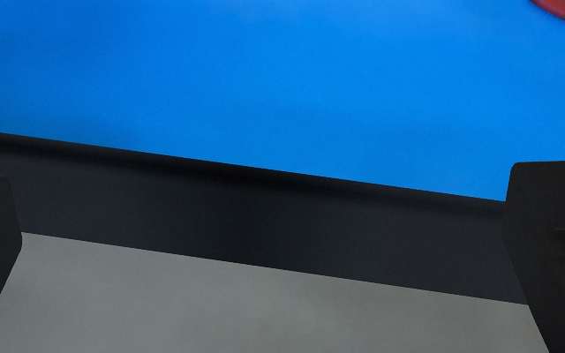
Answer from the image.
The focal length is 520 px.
Is 0.3 m more than the distance from the fingertips to the spot at (548, 8)?
yep
